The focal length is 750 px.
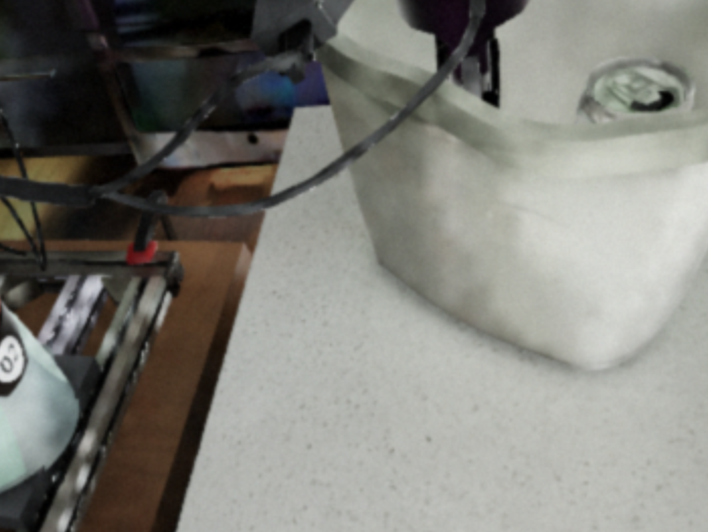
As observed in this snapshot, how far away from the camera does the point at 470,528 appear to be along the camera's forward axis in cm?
42.3

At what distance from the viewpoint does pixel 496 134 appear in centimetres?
35.2

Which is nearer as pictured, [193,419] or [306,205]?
[306,205]

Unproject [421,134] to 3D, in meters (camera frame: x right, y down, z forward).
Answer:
(0.035, -0.070, 0.405)

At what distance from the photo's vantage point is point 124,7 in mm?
1793

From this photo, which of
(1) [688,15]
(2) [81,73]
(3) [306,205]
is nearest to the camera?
(1) [688,15]

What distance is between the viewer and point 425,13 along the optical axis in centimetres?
40.0

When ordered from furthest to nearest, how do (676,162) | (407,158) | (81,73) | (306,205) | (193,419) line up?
(81,73) → (193,419) → (306,205) → (407,158) → (676,162)

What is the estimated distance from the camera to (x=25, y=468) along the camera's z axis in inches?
24.01

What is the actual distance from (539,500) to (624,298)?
0.12 metres

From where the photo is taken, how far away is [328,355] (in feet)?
1.71

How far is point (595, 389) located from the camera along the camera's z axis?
479 millimetres

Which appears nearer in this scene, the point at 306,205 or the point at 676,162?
the point at 676,162

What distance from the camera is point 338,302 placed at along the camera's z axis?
0.56 metres

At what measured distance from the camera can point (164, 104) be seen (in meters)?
1.99

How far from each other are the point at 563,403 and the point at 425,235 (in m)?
0.13

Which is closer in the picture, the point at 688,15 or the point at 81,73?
the point at 688,15

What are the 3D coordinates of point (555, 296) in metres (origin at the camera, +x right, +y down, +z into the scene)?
(0.114, 0.018, 0.442)

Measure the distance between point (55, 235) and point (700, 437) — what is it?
199.6 centimetres

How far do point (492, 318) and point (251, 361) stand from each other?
16.8 cm

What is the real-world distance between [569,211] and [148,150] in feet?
6.16

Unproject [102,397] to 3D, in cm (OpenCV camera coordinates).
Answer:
(-24.2, 12.6, 69.2)

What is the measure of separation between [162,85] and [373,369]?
162.6cm
